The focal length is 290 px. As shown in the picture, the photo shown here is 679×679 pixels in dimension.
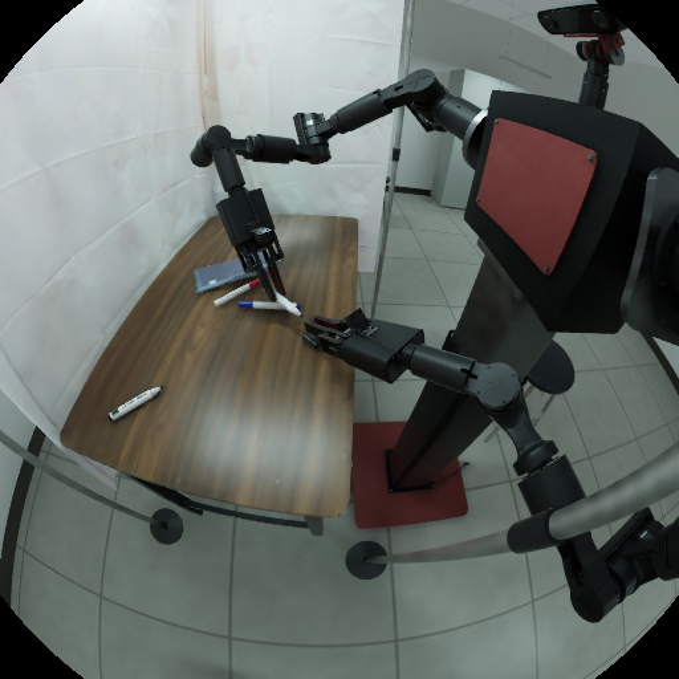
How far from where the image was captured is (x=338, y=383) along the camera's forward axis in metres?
0.539

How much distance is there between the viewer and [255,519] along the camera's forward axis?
0.812 m

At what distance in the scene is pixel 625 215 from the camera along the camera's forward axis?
0.566ft

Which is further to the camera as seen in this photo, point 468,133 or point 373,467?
point 373,467

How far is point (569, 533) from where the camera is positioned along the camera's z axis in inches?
4.37

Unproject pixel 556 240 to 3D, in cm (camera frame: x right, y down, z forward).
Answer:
(25.1, -11.4, 26.1)

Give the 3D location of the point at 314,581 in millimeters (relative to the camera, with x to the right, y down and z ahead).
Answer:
(-89, 880, 808)

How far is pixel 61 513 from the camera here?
766 mm

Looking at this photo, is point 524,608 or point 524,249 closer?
point 524,249

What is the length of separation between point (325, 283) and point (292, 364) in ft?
0.902

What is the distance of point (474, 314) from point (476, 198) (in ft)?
0.707

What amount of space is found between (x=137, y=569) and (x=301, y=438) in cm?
110.6

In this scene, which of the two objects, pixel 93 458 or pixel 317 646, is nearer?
pixel 93 458

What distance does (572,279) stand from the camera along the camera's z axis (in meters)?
0.246

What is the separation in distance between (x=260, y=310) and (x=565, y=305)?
0.601m

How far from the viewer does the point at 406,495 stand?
1.036 m

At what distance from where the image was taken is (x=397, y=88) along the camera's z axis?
1.627 ft
